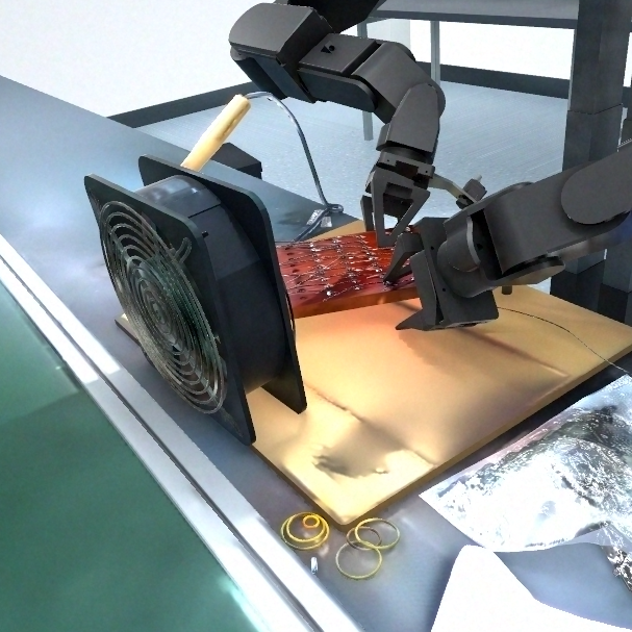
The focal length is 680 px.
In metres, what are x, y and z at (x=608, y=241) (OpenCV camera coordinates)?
(0.228, -0.058, 0.534)

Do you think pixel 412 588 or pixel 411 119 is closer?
pixel 412 588

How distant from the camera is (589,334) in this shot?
666 mm

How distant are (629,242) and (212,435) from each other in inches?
29.62

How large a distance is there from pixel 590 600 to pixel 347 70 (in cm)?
63.9

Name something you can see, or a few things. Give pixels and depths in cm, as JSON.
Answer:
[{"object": "soldering iron", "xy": [210, 148], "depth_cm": 89.1}, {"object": "power cord", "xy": [309, 159], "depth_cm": 98.9}, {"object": "black fan", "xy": [181, 236], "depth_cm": 48.9}, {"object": "clear plastic bag", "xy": [531, 503], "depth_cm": 47.1}]

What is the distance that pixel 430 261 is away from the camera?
0.614 meters

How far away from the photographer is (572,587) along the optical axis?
1.432 ft

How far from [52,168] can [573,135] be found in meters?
0.992

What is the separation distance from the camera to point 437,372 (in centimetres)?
63.7

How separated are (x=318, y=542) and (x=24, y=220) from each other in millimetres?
875

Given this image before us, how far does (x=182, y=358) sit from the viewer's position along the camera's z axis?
67.8 centimetres

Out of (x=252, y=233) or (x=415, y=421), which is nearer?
(x=252, y=233)

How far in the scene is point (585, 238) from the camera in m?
0.514

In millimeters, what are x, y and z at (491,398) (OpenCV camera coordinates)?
(154, 72, 596)

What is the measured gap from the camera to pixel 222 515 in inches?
20.77

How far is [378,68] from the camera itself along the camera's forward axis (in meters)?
0.800

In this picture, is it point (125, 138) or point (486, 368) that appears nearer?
point (486, 368)
